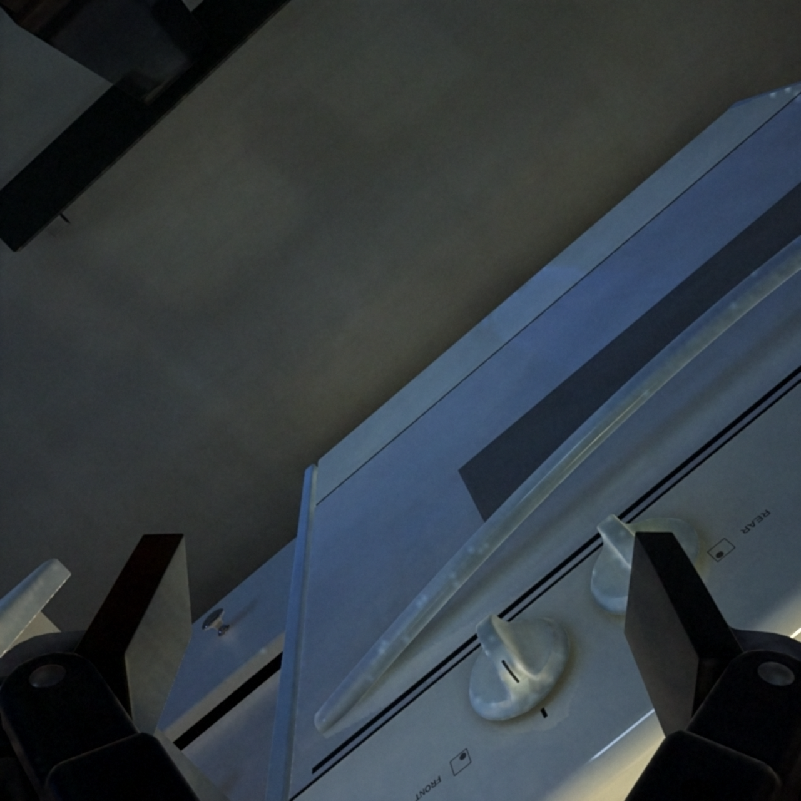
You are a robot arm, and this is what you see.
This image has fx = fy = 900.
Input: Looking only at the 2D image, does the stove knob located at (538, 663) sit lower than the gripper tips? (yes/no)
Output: Yes.
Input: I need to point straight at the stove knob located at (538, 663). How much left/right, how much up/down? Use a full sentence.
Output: The in-plane displacement between the gripper axis and the stove knob located at (538, 663) amounts to 5.9 centimeters to the right and 15.8 centimeters down.
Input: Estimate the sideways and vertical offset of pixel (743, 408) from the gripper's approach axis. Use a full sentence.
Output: To line the gripper up with pixel (743, 408) in its own frame, it should move 18.2 centimeters to the right and 8.2 centimeters down.
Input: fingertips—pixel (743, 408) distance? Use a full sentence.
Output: From the end effector fingertips to pixel (743, 408) it is 36.0 centimeters.
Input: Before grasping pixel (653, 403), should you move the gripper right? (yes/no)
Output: yes
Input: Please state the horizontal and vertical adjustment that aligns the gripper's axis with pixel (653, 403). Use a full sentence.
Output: Aligning the claw with pixel (653, 403) in the tool frame takes 16.0 centimeters to the right and 11.1 centimeters down.
